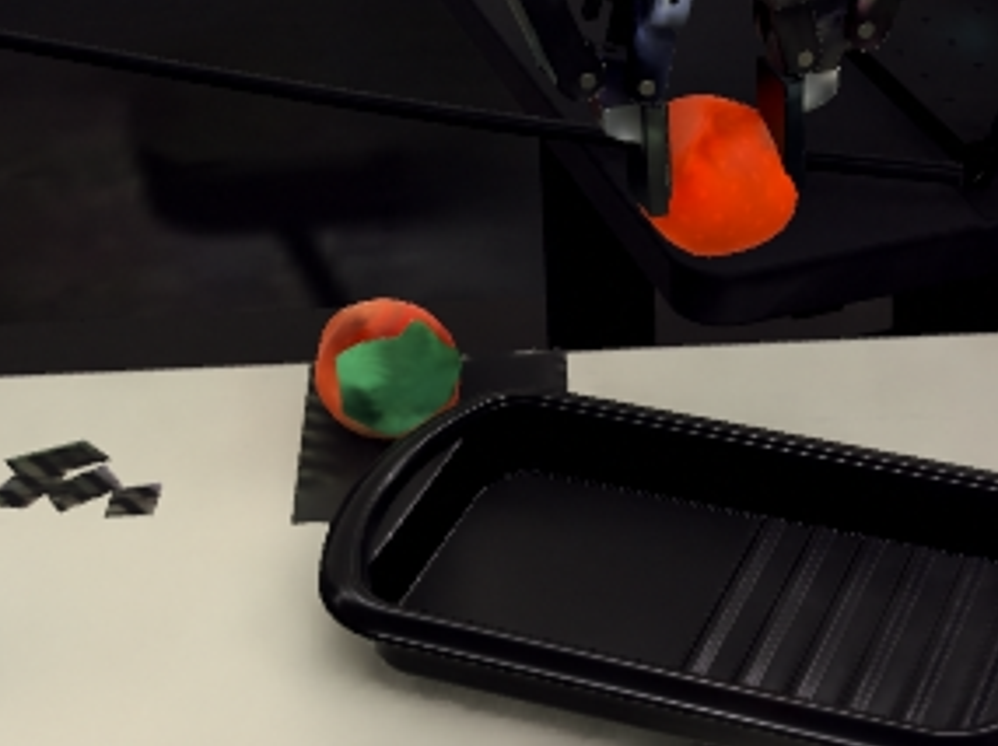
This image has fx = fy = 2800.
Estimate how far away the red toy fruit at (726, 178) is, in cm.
85.5
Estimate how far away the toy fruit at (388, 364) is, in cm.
104.0
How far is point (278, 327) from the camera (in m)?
2.62
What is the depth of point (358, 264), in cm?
271.7
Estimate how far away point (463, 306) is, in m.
2.63
